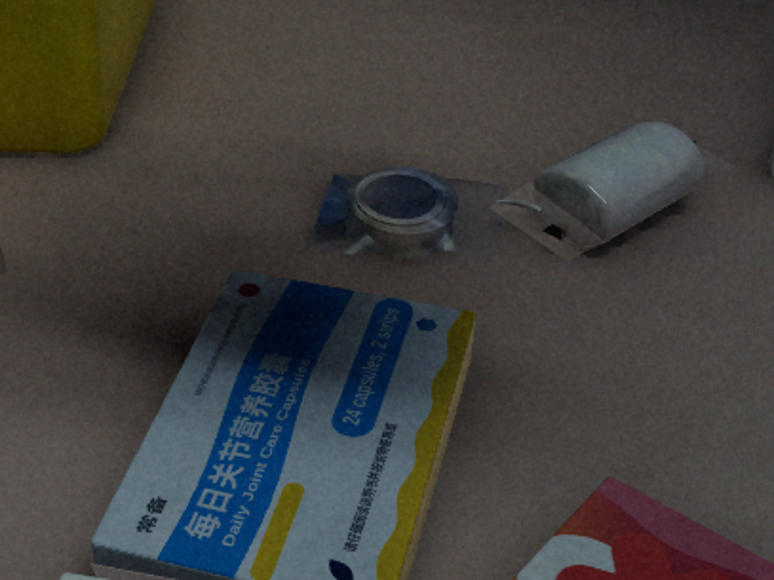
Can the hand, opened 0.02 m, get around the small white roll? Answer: no
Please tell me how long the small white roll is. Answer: I make the small white roll about 0.068 m.
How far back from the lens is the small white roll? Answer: 0.444 m from the camera.
